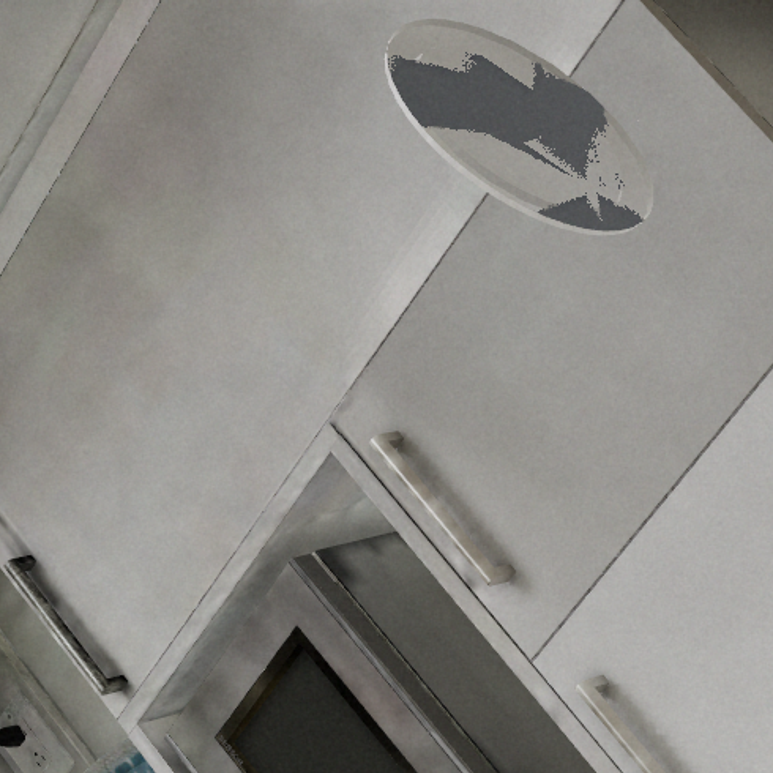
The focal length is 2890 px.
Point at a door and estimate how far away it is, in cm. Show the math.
Location: (677, 308)
Opposite edges: (416, 523), (760, 113)
Size in pixels = √((760 - 416)² + (523 - 113)²) = 535 px
Physical size ≈ 46.9 cm
Distance = focal length × physical size / size in pixels = 2890 × 46.9 / 535 = 253.3 cm
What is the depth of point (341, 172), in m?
2.55
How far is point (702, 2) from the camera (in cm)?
238.7
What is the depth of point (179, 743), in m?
2.82
